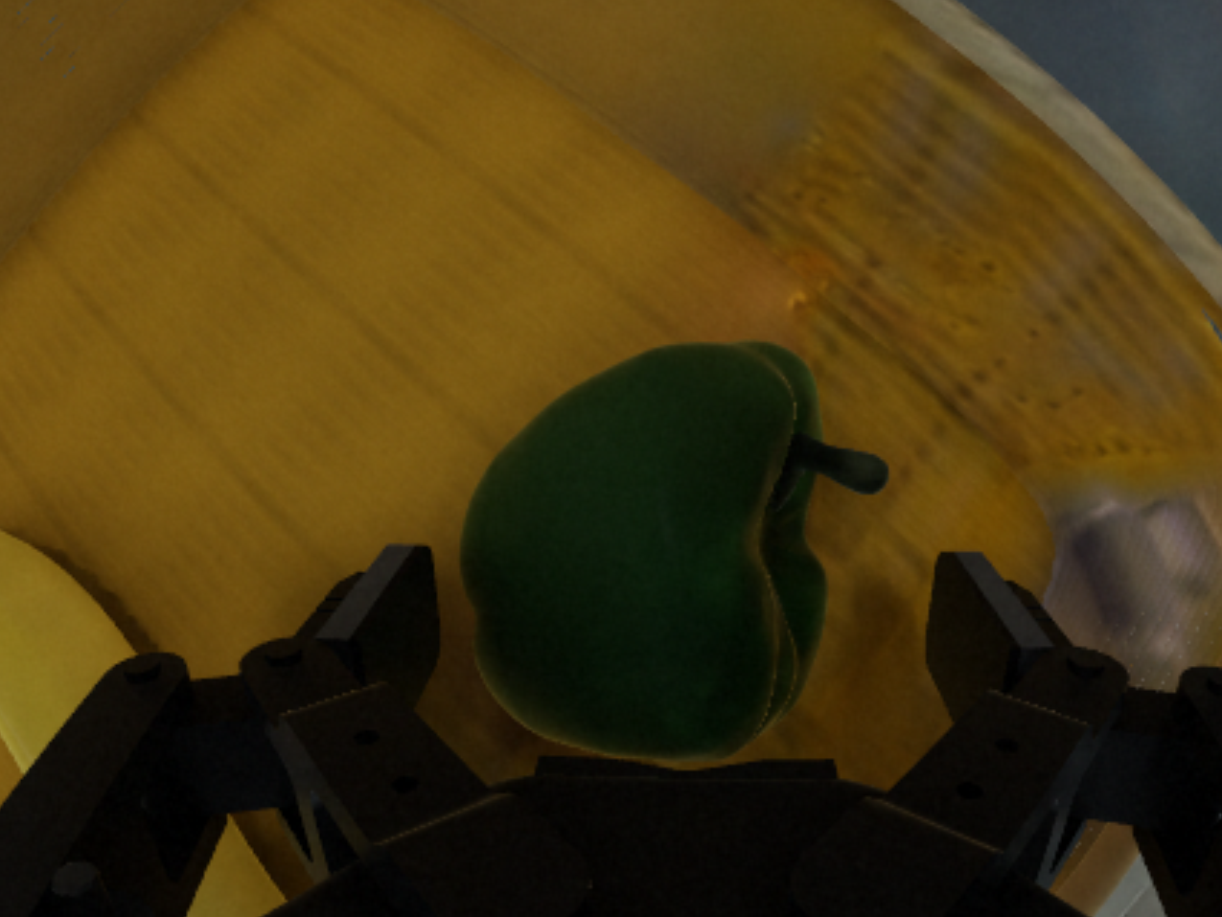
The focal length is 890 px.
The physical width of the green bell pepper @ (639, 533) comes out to 63mm.
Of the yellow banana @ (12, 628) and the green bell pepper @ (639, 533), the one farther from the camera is the yellow banana.
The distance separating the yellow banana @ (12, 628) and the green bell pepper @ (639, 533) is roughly 136mm.
